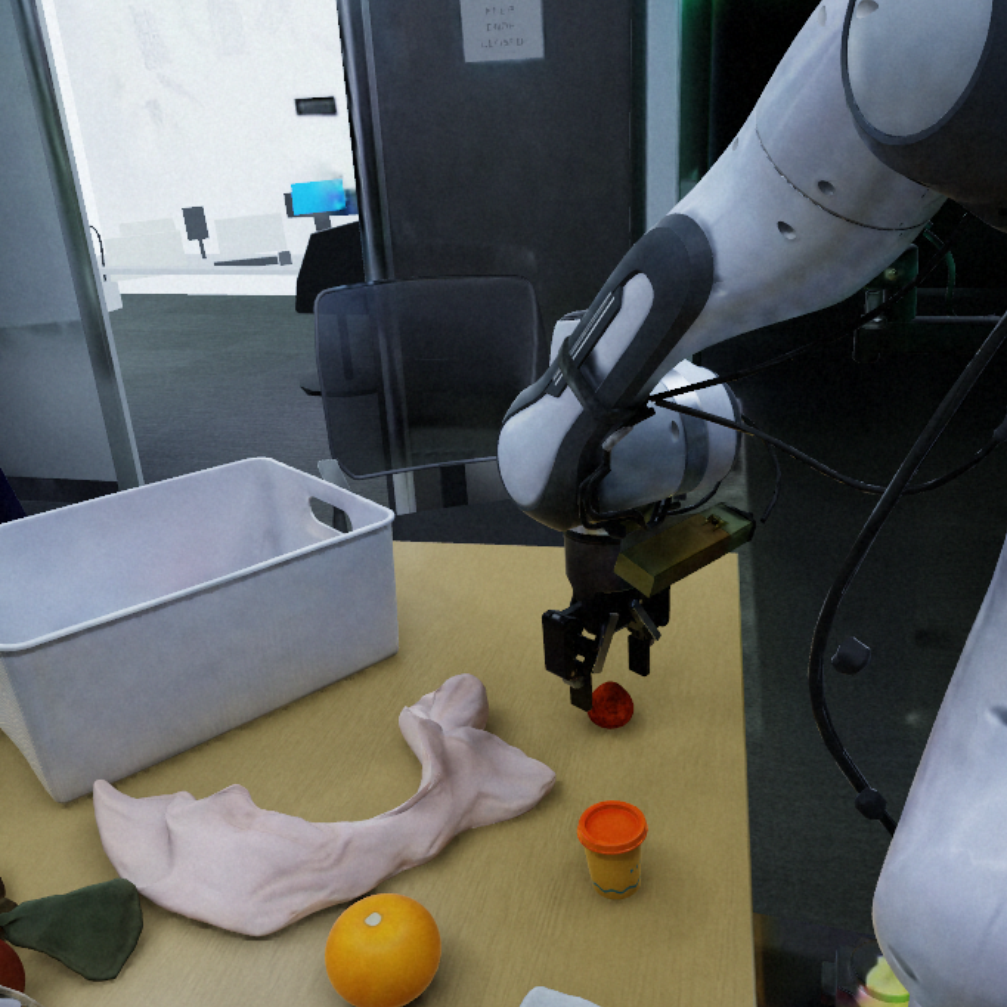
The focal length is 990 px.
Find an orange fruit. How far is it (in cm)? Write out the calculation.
Position in the image: (369, 957)
Opposite edges: (324, 952), (441, 952)
Apparent size = 441 - 324 = 117 px
Actual size ≈ 7.3 cm
Distance from the camera = focal length * actual size / apparent size = 990 * 7.3 / 117 = 61.8 cm
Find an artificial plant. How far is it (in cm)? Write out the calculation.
Position in the image: (89, 932)
Opposite edges: (65, 893), (86, 978)
Apparent size = sqrt((86 - 65)^2 + (978 - 893)^2) = 88 px
Actual size ≈ 5.9 cm
Distance from the camera = focal length * actual size / apparent size = 990 * 5.9 / 88 = 66.4 cm
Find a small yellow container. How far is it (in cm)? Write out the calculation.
Position in the image: (616, 871)
Opposite edges: (590, 872), (640, 871)
Apparent size = sqrt((640 - 590)^2 + (872 - 871)^2) = 50 px
Actual size ≈ 3.7 cm
Distance from the camera = focal length * actual size / apparent size = 990 * 3.7 / 50 = 73.3 cm
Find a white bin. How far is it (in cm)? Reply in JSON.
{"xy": [172, 606], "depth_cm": 84.5}
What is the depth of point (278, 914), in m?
0.696
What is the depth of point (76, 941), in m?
0.669
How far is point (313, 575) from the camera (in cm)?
94.1
